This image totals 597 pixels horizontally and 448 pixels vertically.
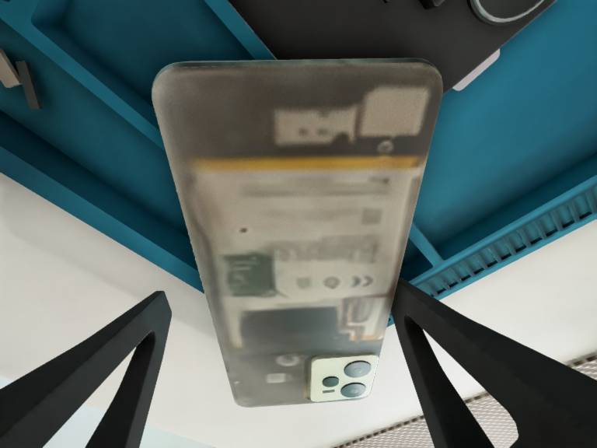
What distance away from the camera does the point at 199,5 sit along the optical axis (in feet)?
0.242

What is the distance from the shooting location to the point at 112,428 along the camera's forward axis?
8.2 centimetres

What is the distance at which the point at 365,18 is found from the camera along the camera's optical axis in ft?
0.240

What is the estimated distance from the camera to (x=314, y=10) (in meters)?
0.072

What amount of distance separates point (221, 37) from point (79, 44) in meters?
0.041

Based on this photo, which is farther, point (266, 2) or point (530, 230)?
point (530, 230)

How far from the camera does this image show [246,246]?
0.302ft

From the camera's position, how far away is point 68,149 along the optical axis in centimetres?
9.4

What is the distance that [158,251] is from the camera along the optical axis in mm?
104

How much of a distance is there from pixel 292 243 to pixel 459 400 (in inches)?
2.95

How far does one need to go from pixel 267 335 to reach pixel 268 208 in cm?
6.2

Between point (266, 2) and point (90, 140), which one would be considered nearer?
point (266, 2)

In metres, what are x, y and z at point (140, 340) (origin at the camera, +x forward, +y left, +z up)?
(0.088, 0.052, -0.038)

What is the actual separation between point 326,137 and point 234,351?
0.330ft

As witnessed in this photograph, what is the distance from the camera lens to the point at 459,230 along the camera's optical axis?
0.384ft

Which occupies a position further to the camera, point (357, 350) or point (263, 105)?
point (357, 350)

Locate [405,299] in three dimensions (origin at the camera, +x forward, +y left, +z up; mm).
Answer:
(102, -40, -28)
